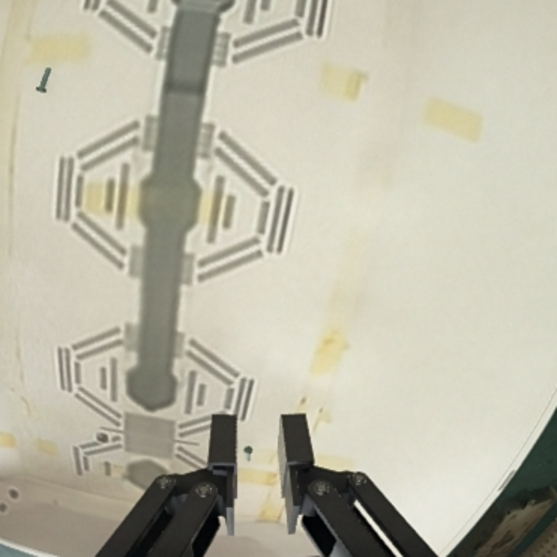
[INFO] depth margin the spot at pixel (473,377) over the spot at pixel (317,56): 36 millimeters.
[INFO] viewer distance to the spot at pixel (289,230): 145 millimeters.
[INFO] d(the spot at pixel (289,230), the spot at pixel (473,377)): 109 millimeters.
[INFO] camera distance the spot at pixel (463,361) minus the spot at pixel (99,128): 35 millimeters.
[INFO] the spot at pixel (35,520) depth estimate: 171 millimeters.
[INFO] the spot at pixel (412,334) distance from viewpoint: 159 millimeters.
